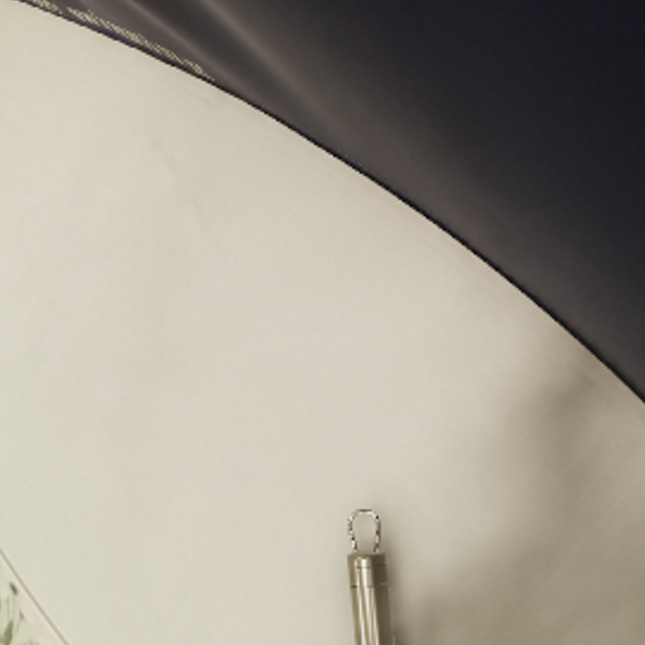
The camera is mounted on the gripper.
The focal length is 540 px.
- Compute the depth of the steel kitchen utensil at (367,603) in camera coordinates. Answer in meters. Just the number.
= 0.176
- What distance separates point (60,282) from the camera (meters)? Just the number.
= 0.271
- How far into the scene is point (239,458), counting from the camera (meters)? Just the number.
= 0.219
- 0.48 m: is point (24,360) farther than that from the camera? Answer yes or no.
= no
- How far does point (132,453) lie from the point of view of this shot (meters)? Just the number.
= 0.235
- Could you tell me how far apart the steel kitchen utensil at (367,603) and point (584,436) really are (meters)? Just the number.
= 0.104
